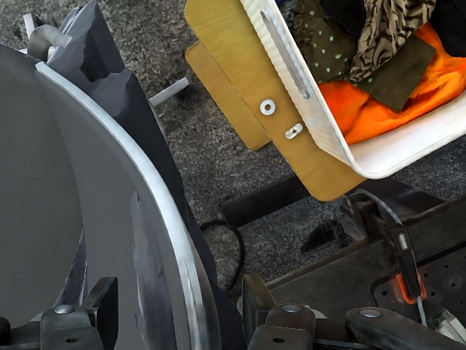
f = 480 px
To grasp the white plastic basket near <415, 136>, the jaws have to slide right.
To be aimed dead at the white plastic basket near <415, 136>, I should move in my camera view up.
